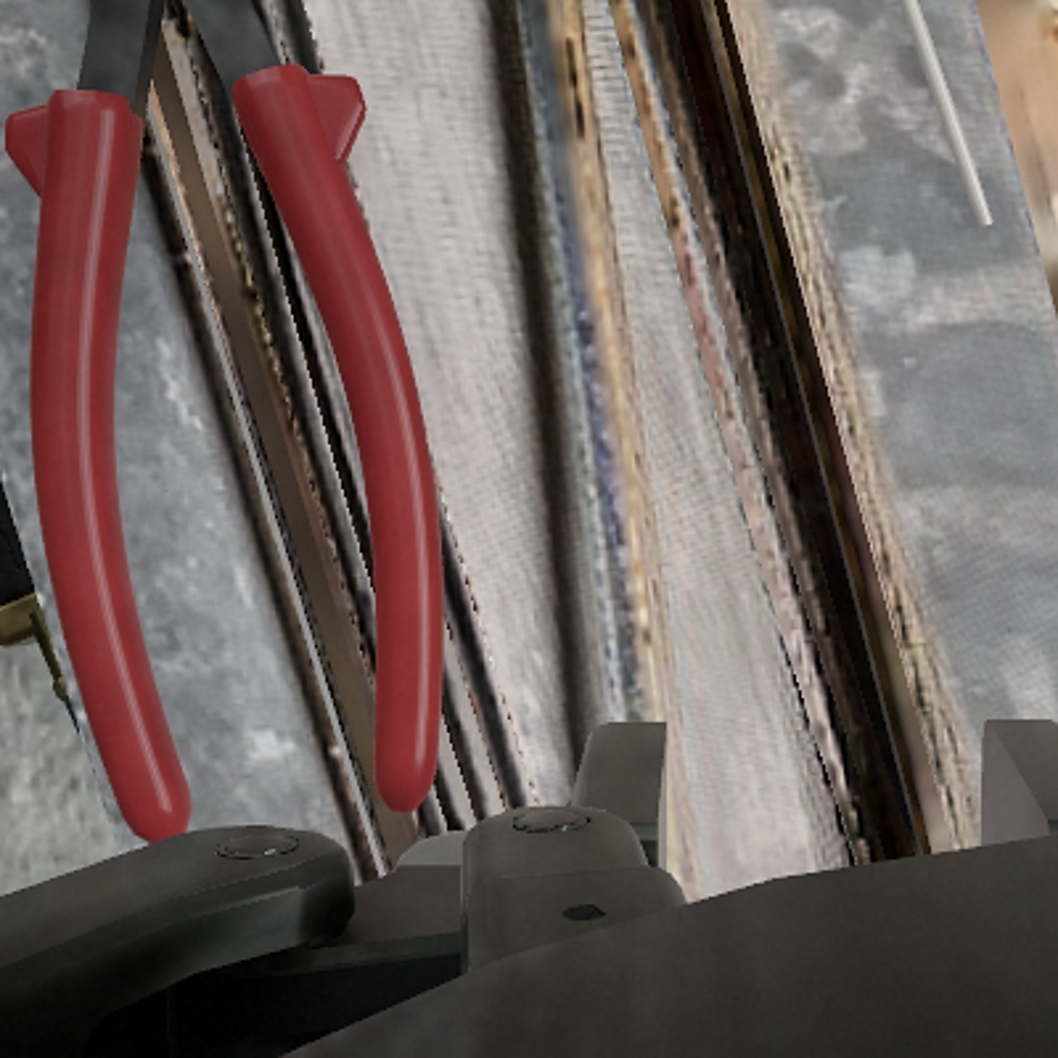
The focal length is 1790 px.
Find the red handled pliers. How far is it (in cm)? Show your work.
Location: (72, 368)
Edges: (83, 55), (110, 785)
Apparent size = √((110 - 83)² + (785 - 55)²) = 730 px
Real size ≈ 11.7 cm
Depth = focal length × real size / apparent size = 1790 × 11.7 / 730 = 28.7 cm
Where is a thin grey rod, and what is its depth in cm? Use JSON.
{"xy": [940, 99], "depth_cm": 29.8}
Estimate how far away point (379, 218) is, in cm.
29.2
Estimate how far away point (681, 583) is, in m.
0.295
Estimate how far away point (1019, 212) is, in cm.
30.2
